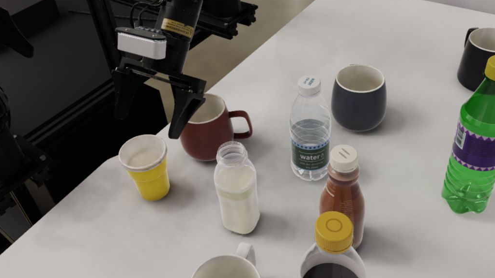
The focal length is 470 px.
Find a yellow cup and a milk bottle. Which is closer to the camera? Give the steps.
Yellow cup: pixel (153, 181), depth ~ 71.5 cm
Milk bottle: pixel (230, 160), depth ~ 59.2 cm
Comparison: 59.2 < 71.5
Closer to the camera: milk bottle
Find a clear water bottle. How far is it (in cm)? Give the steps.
Pixel: (315, 128)
Endpoints: (289, 128), (330, 128)
Size in pixels = 330 - 289 = 41 px
Actual size ~ 5.9 cm
Distance from the camera = focal length * actual size / size in pixels = 470 * 5.9 / 41 = 67.6 cm
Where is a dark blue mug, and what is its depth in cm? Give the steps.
Pixel: (353, 99)
Endpoints: (358, 64), (358, 131)
Size in pixels = 131 - 64 = 67 px
Actual size ~ 11.6 cm
Distance from the camera = focal length * actual size / size in pixels = 470 * 11.6 / 67 = 81.4 cm
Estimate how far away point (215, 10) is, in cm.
111.6
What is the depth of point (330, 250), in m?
0.382
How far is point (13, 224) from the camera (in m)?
1.395
